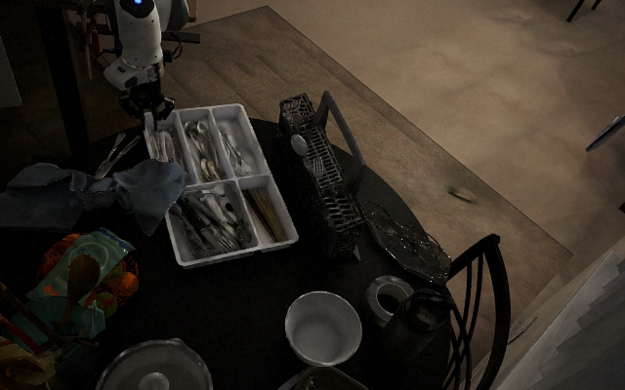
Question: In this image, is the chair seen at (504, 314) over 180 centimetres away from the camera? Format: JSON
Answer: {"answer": false}

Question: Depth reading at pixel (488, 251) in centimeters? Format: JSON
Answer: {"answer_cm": 123}

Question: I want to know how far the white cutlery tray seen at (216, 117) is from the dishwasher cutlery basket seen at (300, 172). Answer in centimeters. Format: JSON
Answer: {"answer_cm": 35}

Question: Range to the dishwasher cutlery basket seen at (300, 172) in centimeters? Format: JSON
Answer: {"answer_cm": 128}

